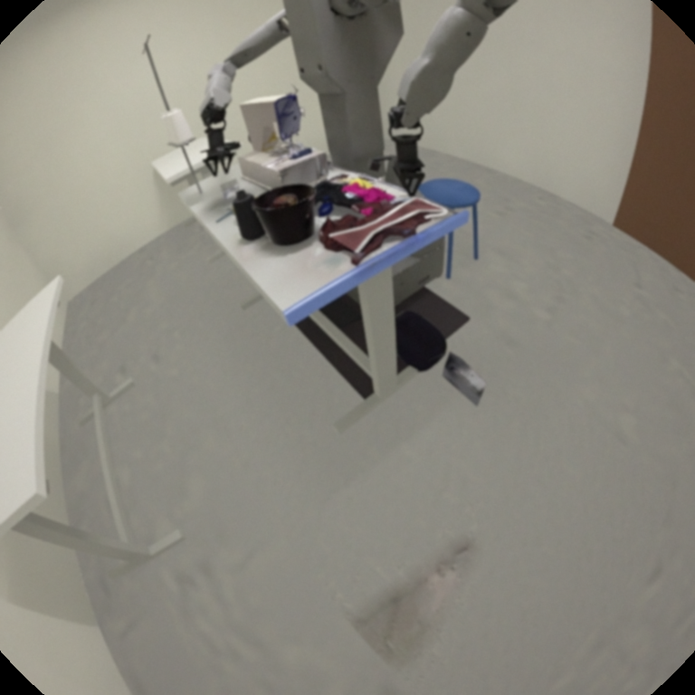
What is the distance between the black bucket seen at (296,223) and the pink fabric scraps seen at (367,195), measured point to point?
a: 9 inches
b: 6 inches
a
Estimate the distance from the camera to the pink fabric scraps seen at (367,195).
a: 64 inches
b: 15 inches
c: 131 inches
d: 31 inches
d
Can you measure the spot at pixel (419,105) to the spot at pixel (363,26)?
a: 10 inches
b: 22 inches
b
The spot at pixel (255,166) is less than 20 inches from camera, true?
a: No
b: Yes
a
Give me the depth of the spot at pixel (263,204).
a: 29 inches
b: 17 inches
a
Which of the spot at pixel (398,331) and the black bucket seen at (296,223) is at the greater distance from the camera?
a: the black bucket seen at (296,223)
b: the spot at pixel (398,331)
b
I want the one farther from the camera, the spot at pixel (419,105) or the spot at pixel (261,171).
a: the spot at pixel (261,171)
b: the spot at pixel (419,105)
a
